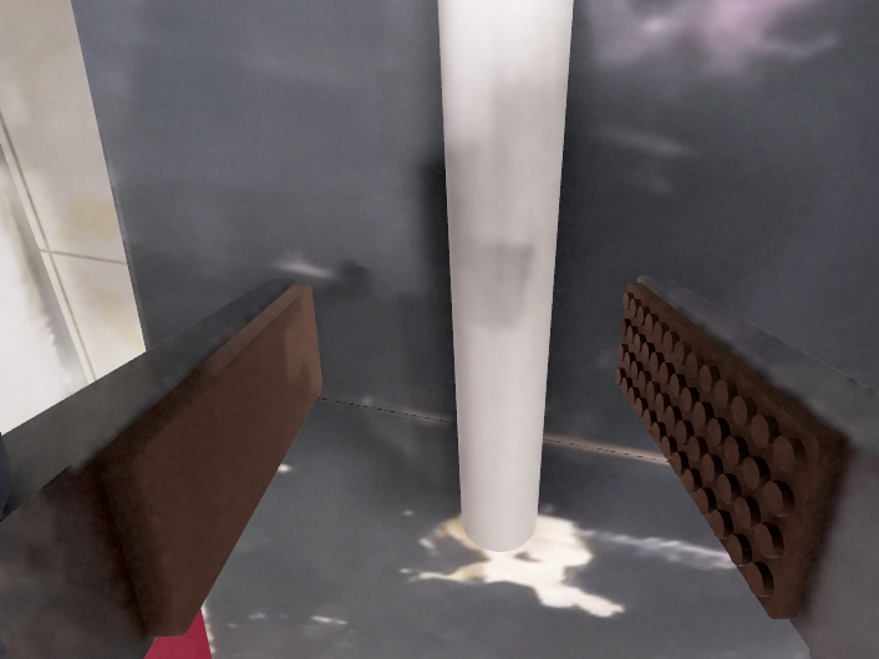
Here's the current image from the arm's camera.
How much higher or lower than the tool line is the white cylindrical tube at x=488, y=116, as seen by the wrist camera? Use centimeters.
up 3.8

State the lateral offset of the white cylindrical tube with respect to the gripper tips. Use centimeters.
right 0.4

What lateral correction lines the TCP up with the spot at x=603, y=28? Use centimeters.
right 3.1

Check whether the end effector's approach axis comes within 2.7cm of the spot at x=677, y=140.
Nope.

